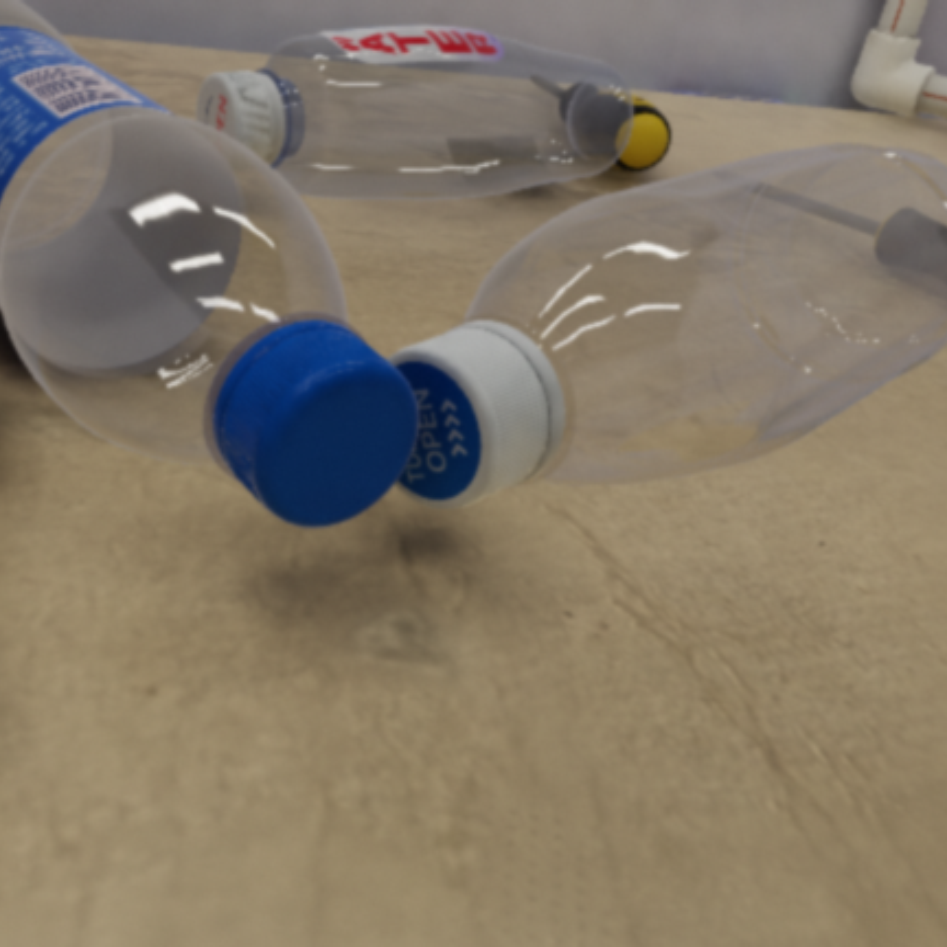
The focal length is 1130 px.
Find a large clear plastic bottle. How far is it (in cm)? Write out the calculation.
Position in the image: (755, 248)
Edges: (693, 173), (765, 453)
Size in the image = √((765 - 693)² + (453 - 173)²) = 289 px
True size ≈ 6.2 cm
Depth = focal length · true size / size in the image = 1130 · 6.2 / 289 = 24.2 cm
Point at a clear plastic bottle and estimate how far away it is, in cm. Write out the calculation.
Position in the image: (404, 84)
Edges: (445, 26), (445, 199)
Size in the image = 199 - 26 = 173 px
True size ≈ 5.9 cm
Depth = focal length · true size / size in the image = 1130 · 5.9 / 173 = 38.5 cm
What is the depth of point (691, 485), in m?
0.253
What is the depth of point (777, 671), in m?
0.196
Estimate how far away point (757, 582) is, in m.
0.221
